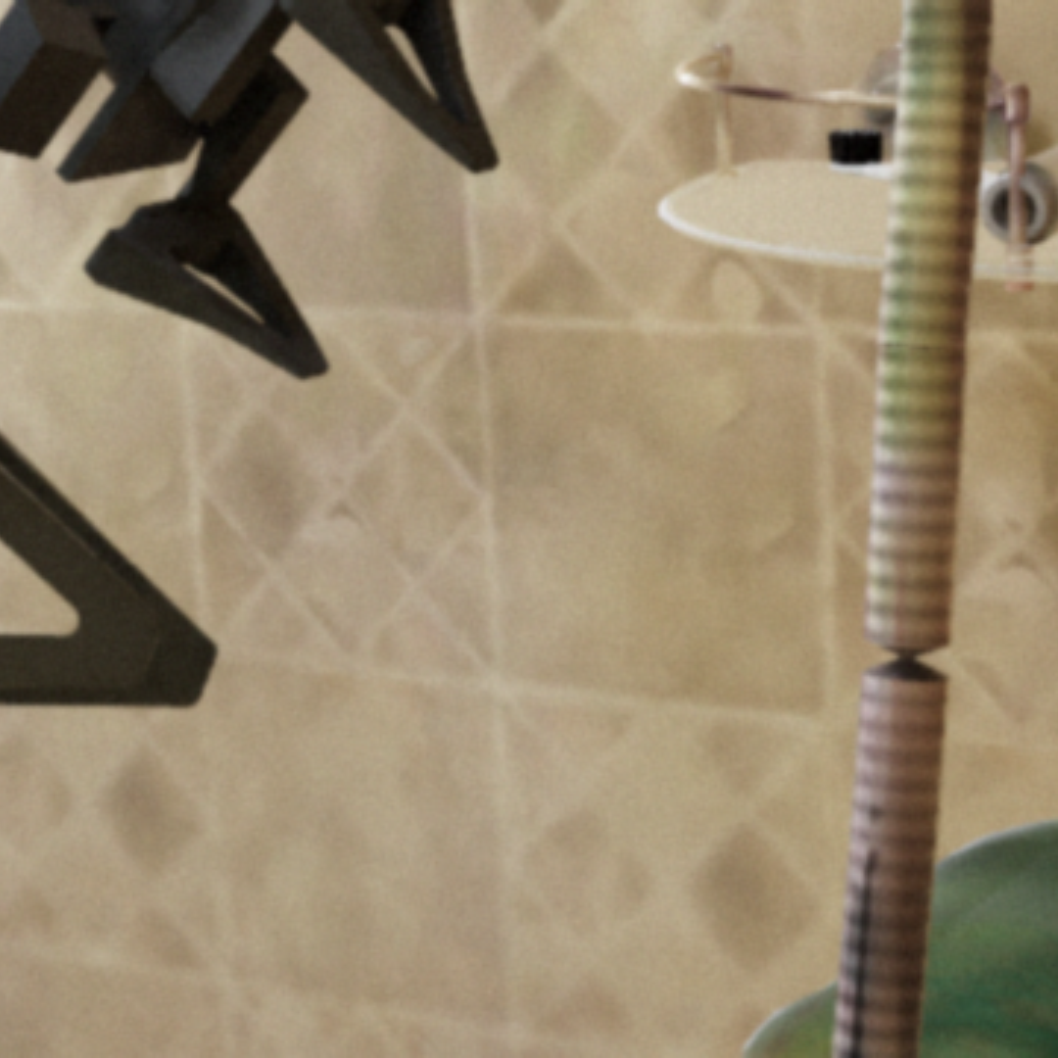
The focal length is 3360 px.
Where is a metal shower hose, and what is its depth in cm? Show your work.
Position in the image: (936, 263)
Endpoints: (870, 526), (957, 531)
Apparent size = √((957 − 870)² + (531 − 526)²) = 87 px
True size ≈ 1.3 cm
Depth = focal length × true size ÷ apparent size = 3360 × 1.3 ÷ 87 = 50.2 cm
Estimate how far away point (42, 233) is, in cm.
147.0
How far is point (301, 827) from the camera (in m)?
1.447
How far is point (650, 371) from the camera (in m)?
1.300
